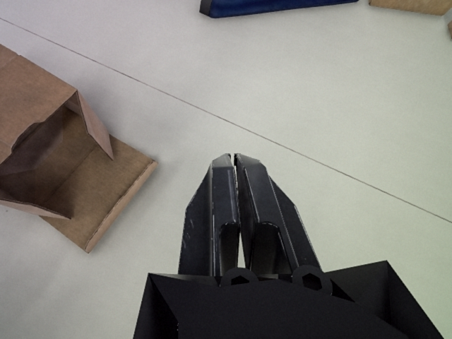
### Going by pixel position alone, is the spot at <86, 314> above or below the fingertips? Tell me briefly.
In the frame, the spot at <86, 314> is below the fingertips.

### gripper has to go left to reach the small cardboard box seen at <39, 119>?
yep

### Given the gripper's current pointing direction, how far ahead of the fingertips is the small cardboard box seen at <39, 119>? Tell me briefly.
Still 8.4 cm.

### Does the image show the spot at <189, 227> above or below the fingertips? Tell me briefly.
In the image, the spot at <189, 227> is below the fingertips.

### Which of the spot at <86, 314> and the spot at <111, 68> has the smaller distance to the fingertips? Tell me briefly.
The spot at <86, 314> — that one's closer.

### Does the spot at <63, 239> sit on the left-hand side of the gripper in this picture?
yep

